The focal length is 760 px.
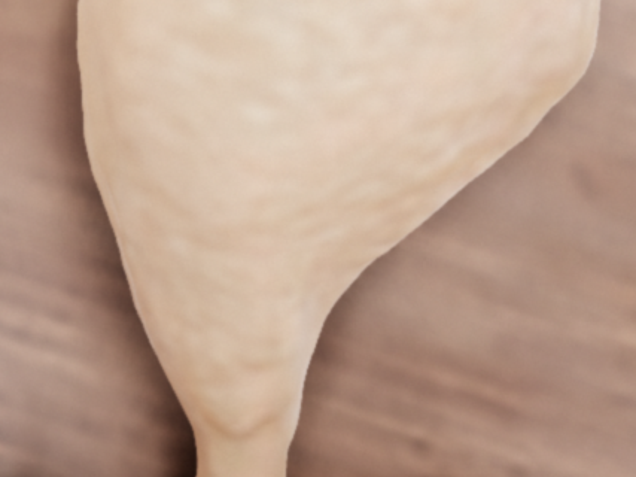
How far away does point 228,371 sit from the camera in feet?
0.245

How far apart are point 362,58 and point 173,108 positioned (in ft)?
0.056

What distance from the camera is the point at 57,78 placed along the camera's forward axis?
0.093 m

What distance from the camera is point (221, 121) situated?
6.3 cm

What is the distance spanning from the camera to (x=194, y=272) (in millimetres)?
71

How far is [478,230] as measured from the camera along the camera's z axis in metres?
0.100

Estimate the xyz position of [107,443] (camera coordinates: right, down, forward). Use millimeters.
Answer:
(-27, 26, 95)

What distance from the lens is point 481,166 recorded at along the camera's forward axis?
0.238 ft

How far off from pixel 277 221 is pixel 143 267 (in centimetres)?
1.6

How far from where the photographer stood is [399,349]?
0.100m

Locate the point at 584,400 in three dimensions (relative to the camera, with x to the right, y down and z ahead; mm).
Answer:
(34, 21, 103)

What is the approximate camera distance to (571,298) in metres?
0.102

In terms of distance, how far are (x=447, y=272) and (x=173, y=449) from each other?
0.042 metres

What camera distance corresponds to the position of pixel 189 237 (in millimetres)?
69

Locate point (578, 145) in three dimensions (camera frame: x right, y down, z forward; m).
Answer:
(0.033, -0.012, 0.102)
